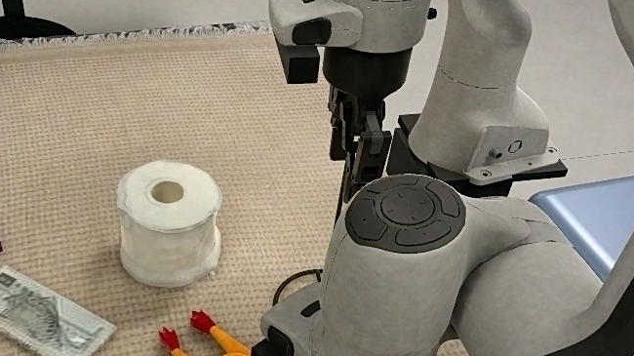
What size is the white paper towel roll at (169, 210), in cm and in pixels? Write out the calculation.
Actual size ≈ 16.2 cm
Endpoints: (169, 159), (169, 287)
Apparent size = 287 - 159 = 128 px
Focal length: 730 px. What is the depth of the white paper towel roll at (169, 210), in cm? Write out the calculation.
Distance from the camera = focal length · actual size / apparent size = 730 · 16.2 / 128 = 92.4 cm
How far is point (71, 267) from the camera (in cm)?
91.7
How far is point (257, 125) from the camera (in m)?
1.16
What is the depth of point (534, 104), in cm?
107.1
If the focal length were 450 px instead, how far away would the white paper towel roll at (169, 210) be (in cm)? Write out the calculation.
Distance from the camera = focal length · actual size / apparent size = 450 · 16.2 / 128 = 57.0 cm
